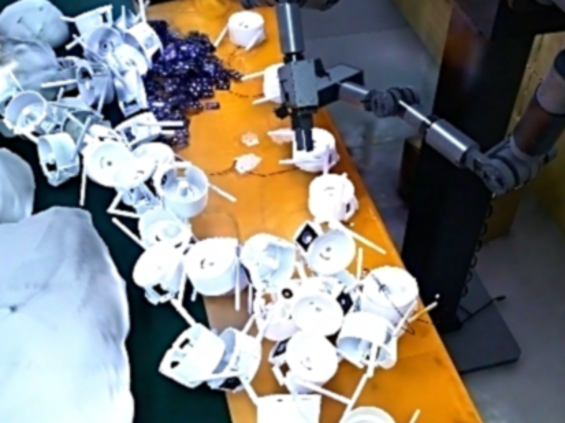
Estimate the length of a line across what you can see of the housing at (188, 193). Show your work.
Physical size ≈ 10.8 cm
Opposite edges: (169, 214), (205, 175)
Size in pixels = √((205 − 169)² + (214 − 175)²) = 53 px
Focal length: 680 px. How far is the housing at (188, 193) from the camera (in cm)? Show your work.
Depth = focal length × physical size ÷ size in pixels = 680 × 10.8 ÷ 53 = 138.6 cm
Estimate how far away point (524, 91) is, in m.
2.528
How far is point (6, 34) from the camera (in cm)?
182.2
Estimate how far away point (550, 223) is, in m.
2.513
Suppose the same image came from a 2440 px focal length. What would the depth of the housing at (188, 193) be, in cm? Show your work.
Depth = focal length × physical size ÷ size in pixels = 2440 × 10.8 ÷ 53 = 497.2 cm
